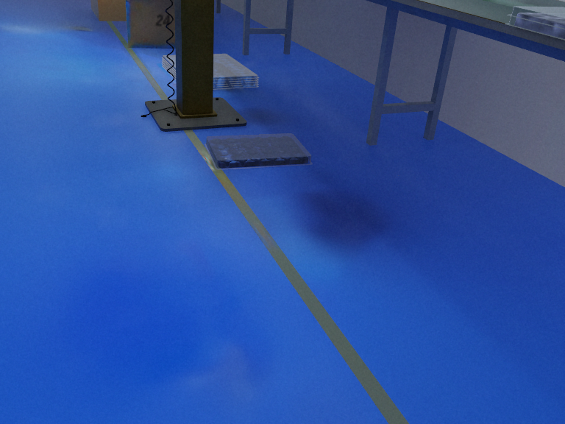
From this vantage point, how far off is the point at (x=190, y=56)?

About 8.7 feet.

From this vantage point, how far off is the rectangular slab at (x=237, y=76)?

About 11.1 feet.

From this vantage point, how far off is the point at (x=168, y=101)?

About 9.8 feet.

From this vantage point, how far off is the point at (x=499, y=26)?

About 4.8 feet.

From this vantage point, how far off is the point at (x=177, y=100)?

About 9.4 feet.

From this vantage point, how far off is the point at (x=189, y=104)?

About 9.1 feet.

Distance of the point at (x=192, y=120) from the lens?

About 9.1 feet.

